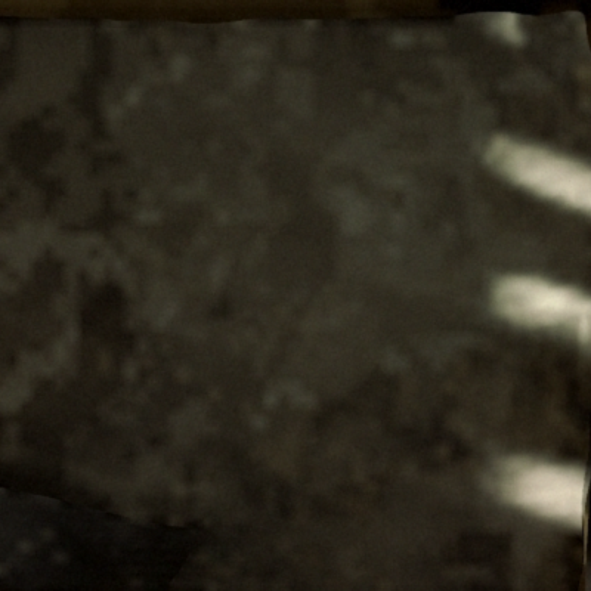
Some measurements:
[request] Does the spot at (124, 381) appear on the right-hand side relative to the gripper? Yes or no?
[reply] No.
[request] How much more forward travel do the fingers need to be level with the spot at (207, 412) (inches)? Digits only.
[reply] 2.5
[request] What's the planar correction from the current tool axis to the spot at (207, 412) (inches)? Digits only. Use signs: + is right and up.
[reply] 0.1, -0.4
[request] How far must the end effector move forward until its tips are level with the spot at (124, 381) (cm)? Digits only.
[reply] 6.5
